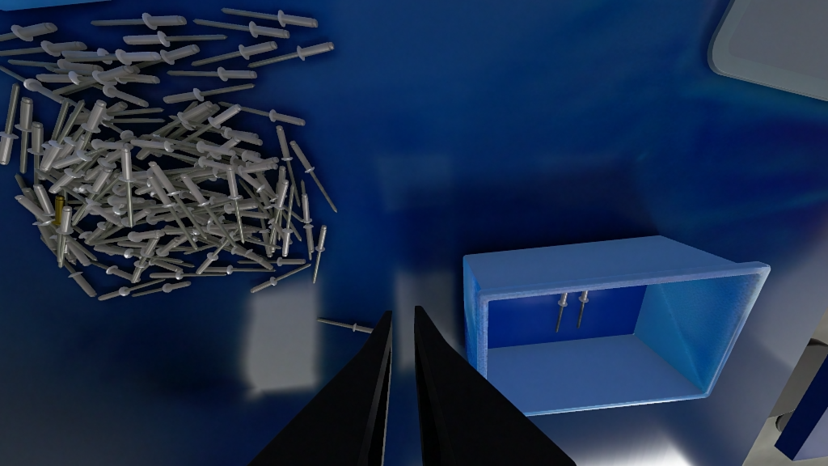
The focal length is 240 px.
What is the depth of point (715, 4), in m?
0.124
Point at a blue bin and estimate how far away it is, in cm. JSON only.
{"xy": [679, 326], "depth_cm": 16.2}
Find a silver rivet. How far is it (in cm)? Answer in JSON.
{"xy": [125, 155], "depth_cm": 12.4}
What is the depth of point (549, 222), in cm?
16.3
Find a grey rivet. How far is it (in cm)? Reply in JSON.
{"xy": [129, 72], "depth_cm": 11.6}
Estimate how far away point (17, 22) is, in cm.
11.6
